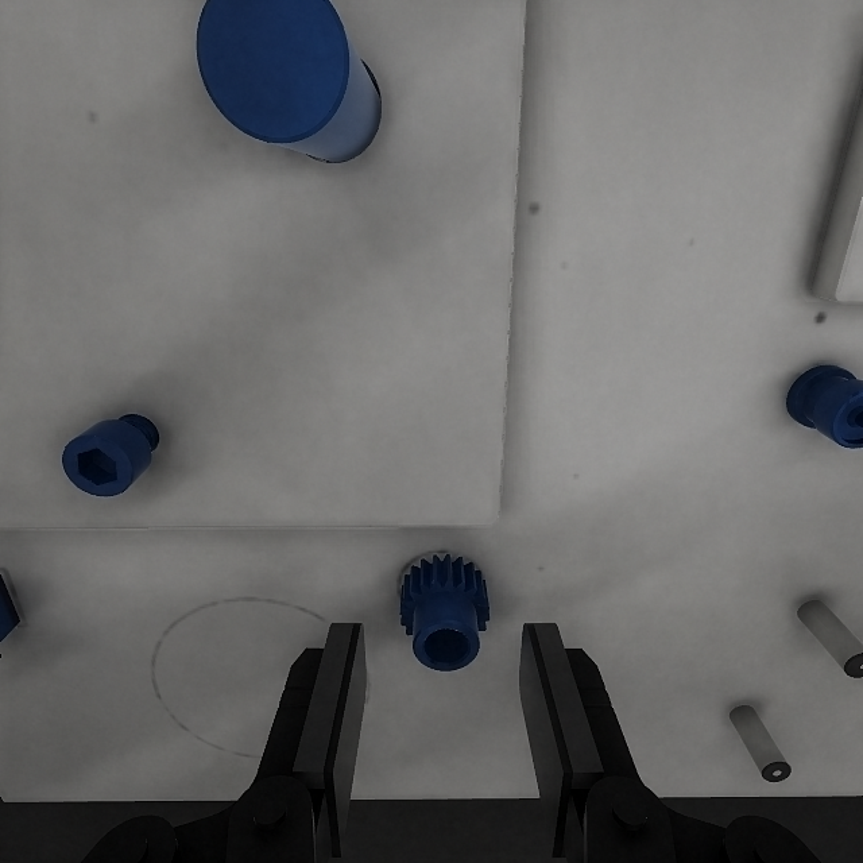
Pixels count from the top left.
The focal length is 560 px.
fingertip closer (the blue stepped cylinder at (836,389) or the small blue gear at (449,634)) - The small blue gear.
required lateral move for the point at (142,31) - Left.
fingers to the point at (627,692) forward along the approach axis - 3 cm.
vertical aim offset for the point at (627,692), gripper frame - Down: 4 cm.
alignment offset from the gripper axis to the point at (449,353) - Right: 0 cm and up: 7 cm.
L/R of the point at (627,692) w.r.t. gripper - Right.
